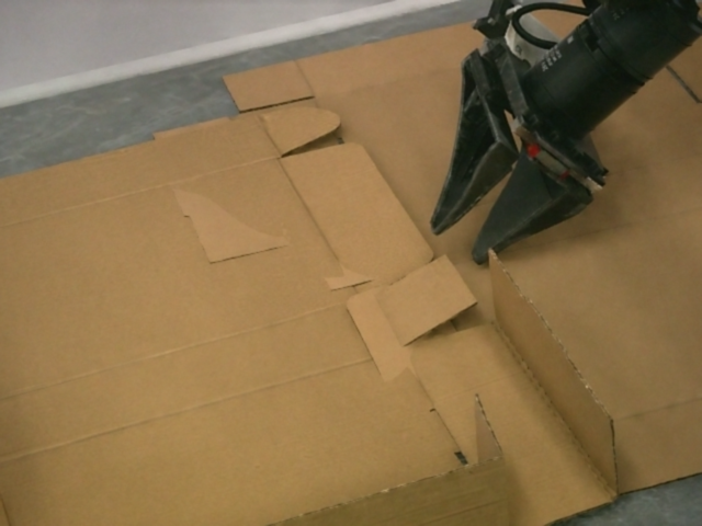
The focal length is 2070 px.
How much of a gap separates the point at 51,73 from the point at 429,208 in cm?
36.9

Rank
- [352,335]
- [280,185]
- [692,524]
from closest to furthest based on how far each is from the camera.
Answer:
[692,524] → [352,335] → [280,185]

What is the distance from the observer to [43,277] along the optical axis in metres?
1.367

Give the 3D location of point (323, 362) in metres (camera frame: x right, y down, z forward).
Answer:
(-0.017, 0.061, 1.275)

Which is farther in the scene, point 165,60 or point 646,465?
point 165,60

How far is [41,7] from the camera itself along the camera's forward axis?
157.4cm

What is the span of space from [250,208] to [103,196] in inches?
4.21

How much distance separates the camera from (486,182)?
129.7 centimetres

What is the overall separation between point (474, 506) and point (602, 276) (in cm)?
26.1

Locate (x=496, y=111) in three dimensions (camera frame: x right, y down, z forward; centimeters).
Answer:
(9.2, -9.7, 131.4)

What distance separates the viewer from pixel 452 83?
153.2 centimetres

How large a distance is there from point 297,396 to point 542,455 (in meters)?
0.158

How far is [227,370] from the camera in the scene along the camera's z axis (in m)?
1.275

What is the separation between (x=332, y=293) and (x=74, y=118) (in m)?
0.308

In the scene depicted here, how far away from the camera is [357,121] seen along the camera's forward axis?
1.499 meters

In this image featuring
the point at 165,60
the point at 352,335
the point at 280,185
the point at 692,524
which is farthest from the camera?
the point at 165,60

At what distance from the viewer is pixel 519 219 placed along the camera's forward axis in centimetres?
132.6

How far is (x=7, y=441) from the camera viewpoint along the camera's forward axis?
4.058 ft

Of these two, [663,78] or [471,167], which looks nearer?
[471,167]

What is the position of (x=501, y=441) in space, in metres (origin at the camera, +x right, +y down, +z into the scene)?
(0.088, 0.104, 1.201)

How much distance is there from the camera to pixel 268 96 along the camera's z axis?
1535 mm

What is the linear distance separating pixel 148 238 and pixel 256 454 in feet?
0.784
